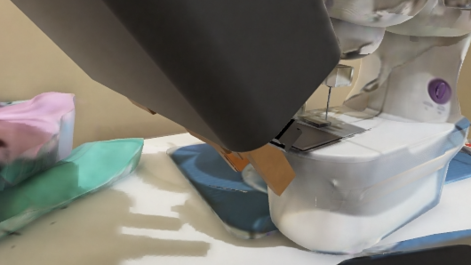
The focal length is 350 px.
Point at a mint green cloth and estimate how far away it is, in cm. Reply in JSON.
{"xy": [27, 205], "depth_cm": 23.1}
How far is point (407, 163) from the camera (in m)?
0.211
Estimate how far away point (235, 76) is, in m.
0.074
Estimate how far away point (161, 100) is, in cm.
9.9
